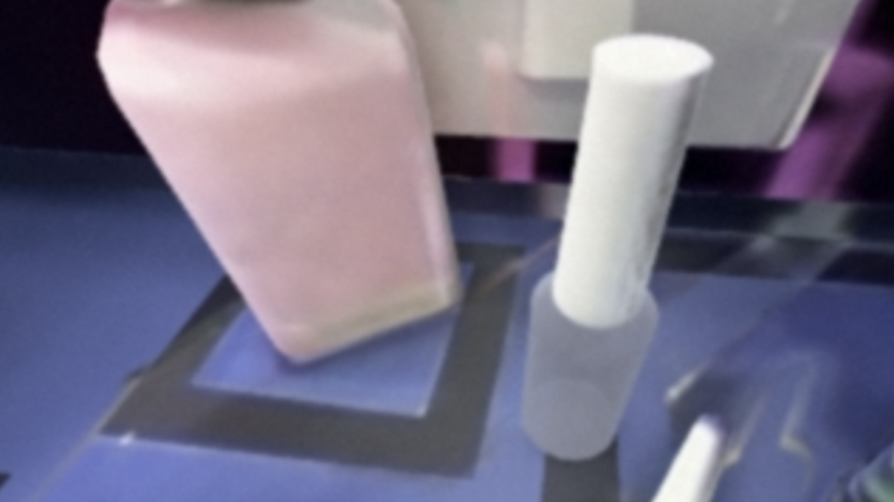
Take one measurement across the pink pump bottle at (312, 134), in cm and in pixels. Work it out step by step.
Physical span ≈ 5.7 cm
Opposite edges: (167, 180), (425, 100)
Span in the image = √((425 − 167)² + (180 − 100)²) = 270 px
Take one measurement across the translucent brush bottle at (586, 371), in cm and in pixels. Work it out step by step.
Physical span ≈ 2.1 cm
Opposite edges: (527, 359), (634, 381)
Span in the image = √((634 − 527)² + (381 − 359)²) = 109 px
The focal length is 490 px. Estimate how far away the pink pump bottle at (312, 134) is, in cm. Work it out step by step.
Depth = focal length × physical span ÷ span in the image = 490 × 5.7 ÷ 270 = 10.3 cm
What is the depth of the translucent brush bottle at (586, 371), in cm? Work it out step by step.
Depth = focal length × physical span ÷ span in the image = 490 × 2.1 ÷ 109 = 9.4 cm
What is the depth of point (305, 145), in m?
0.104
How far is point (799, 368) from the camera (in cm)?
13.6
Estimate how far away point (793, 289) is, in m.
0.157
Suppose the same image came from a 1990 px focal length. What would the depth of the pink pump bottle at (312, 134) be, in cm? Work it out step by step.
Depth = focal length × physical span ÷ span in the image = 1990 × 5.7 ÷ 270 = 42.0 cm
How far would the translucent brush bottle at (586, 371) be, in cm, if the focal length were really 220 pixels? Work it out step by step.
Depth = focal length × physical span ÷ span in the image = 220 × 2.1 ÷ 109 = 4.2 cm
